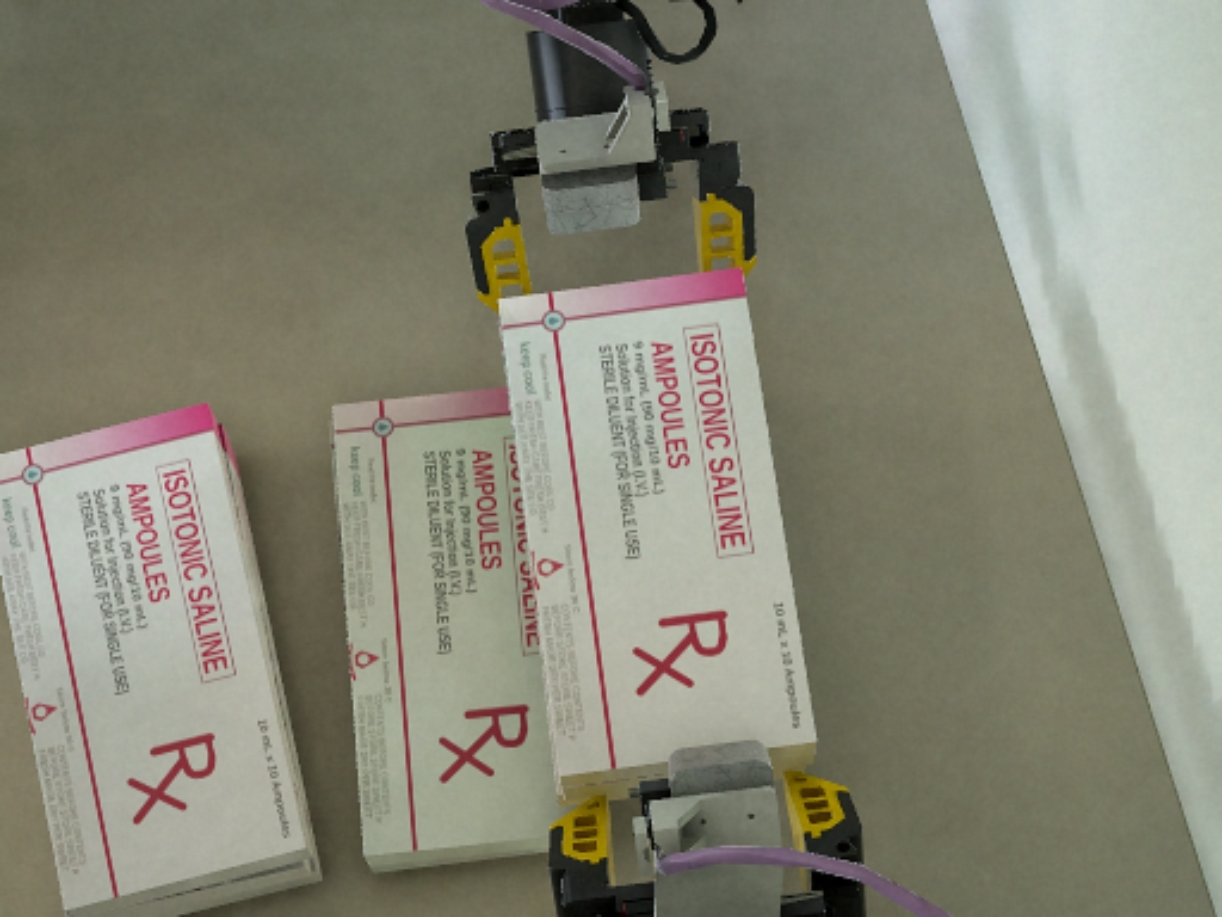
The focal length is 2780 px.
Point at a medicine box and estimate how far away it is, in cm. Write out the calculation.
Pixel: (106, 722)
Edges: (89, 432), (190, 890)
Span in the image = √((190 − 89)² + (890 − 432)²) = 469 px
True span ≈ 22.7 cm
Depth = focal length × true span / span in the image = 2780 × 22.7 / 469 = 134.6 cm
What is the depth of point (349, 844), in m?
1.330
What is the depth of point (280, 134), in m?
1.453
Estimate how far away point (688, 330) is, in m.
1.257
